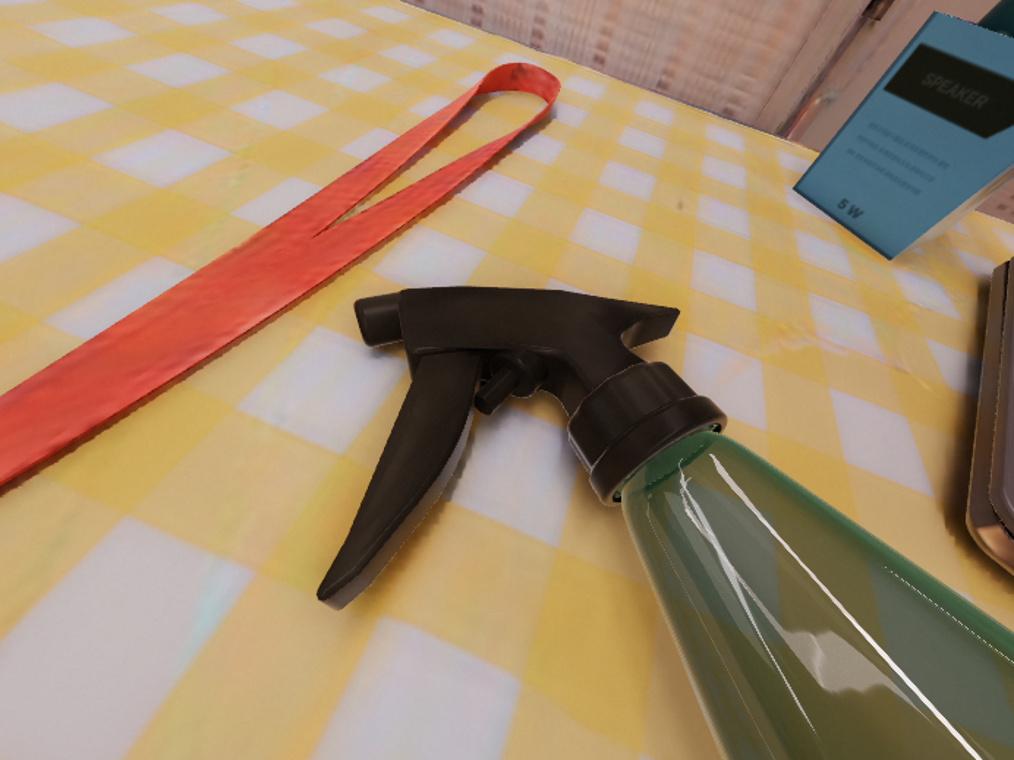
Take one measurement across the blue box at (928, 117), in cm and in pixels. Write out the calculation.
Real size: about 8.5 cm
Opposite edges: (880, 79), (1009, 182)
Size in pixels = sqrt((1009 - 880)^2 + (182 - 79)^2) = 165 px
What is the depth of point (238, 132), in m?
0.146
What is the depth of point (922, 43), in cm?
16.7
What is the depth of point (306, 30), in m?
0.222
